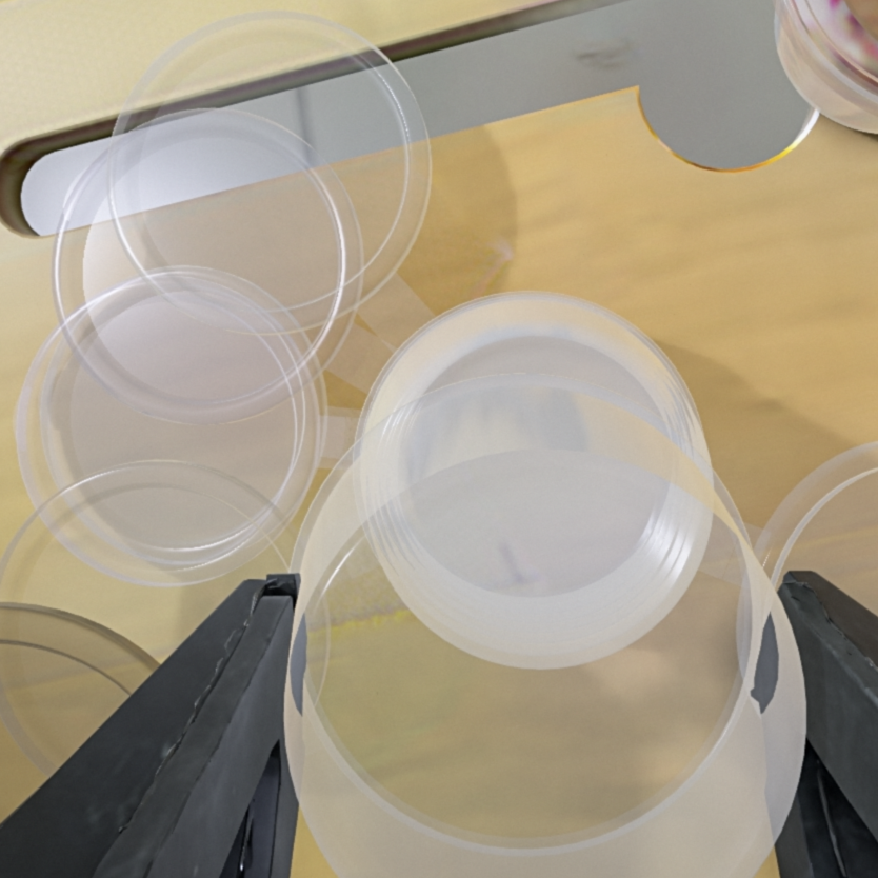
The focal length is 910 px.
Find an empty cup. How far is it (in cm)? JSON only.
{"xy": [532, 525], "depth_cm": 6.9}
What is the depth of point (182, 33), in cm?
17.1
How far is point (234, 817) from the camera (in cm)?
6.2
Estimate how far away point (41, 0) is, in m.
0.17
